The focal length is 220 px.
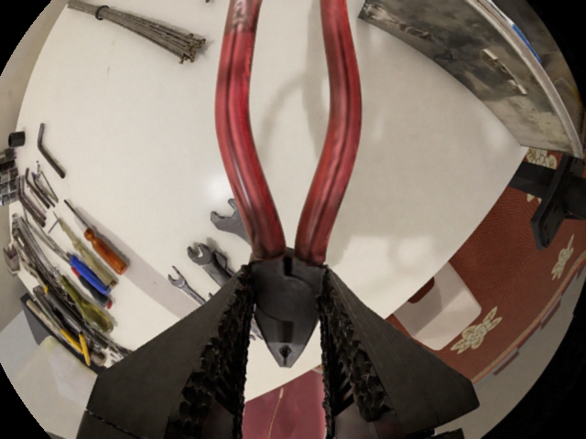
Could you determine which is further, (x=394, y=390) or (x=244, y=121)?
(x=244, y=121)

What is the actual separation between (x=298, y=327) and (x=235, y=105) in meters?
0.10

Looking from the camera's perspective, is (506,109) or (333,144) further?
(506,109)

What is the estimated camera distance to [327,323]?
0.264 feet

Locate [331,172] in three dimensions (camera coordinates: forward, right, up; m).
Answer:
(0.074, 0.013, 0.016)

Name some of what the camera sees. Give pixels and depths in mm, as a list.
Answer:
- wrench (201,259): 184 mm
- orange screwdriver (117,261): 187 mm
- olive handled screwdriver (94,317): 210 mm
- low plastic stool (433,321): 426 mm
- red handled pliers (280,319): 97 mm

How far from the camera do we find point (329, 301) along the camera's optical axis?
0.07 metres

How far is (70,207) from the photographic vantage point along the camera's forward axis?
173mm

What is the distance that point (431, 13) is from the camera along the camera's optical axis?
7.9 cm

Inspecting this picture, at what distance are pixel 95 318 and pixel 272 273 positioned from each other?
0.32m

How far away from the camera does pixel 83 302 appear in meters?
0.21

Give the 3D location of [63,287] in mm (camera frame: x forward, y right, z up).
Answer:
(209, -360, -107)

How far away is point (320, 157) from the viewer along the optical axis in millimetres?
77

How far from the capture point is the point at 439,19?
3.18 inches

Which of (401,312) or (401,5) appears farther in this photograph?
(401,312)

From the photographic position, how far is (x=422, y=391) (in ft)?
0.09

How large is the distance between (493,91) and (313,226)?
0.20 m
